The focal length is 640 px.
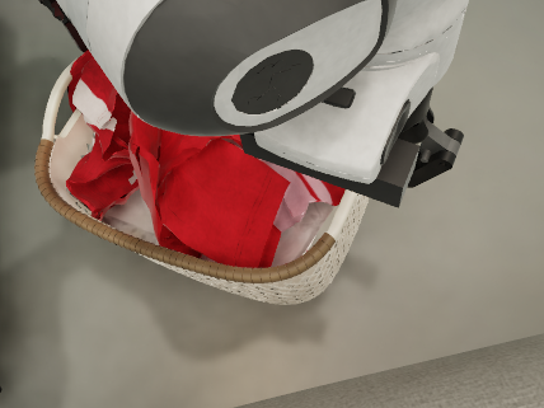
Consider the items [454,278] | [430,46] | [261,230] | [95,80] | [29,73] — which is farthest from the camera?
[29,73]

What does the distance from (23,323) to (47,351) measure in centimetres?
3.9

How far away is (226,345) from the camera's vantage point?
658mm

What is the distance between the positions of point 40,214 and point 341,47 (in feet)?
1.787

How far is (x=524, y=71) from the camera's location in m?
0.790

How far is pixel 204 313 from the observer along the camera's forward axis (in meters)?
0.668

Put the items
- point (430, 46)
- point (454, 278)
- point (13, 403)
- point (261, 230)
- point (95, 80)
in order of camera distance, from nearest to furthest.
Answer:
point (430, 46) → point (261, 230) → point (95, 80) → point (13, 403) → point (454, 278)

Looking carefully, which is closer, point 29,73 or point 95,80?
point 95,80

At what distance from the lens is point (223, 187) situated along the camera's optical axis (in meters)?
0.526

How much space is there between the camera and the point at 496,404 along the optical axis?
342mm

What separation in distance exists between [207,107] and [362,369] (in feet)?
1.620

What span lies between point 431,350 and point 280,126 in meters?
0.438

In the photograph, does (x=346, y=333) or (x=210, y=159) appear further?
(x=346, y=333)

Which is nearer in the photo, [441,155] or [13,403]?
[441,155]

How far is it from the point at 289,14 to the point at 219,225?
326mm

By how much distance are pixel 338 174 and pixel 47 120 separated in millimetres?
360

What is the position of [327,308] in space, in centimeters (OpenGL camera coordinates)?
(5.8, -11.0, -67.7)

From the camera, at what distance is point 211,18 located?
19.9 cm

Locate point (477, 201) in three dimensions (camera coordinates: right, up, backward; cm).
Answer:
(23.2, 0.3, -72.8)

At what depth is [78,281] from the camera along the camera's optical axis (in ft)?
2.208

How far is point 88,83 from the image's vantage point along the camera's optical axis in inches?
22.54

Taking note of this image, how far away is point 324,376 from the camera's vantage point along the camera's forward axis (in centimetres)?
65.2

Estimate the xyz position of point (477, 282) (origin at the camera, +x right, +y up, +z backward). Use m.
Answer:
(0.222, -0.085, -0.695)
